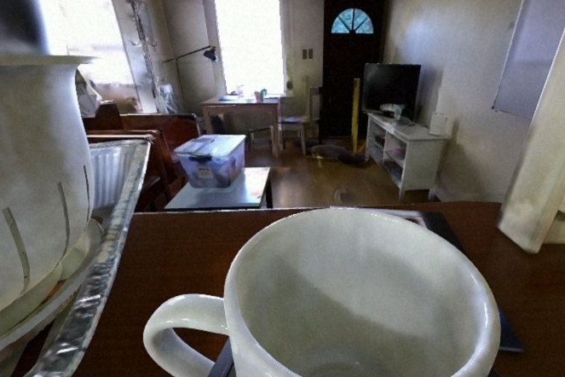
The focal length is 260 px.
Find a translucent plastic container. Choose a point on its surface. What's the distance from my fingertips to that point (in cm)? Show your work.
Where the fingertips would meet: pixel (341, 334), depth ≈ 12.4 cm
Translucent plastic container: pixel (204, 162), depth ≈ 165.2 cm
Ahead = object depth - fingertip depth = 165.2 - 12.4 = 152.8 cm
Right of the fingertips ≈ -72.5 cm
Down from the fingertips ≈ -19.9 cm
Total distance = sqrt(ahead^2 + right^2 + down^2) = sqrt(152.8^2 + (-72.5)^2 + (-19.9)^2) = 170.3 cm
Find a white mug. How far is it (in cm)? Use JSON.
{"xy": [331, 350], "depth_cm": 14.8}
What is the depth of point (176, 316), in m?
0.092
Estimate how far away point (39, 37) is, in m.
0.138
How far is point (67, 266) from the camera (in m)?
0.218
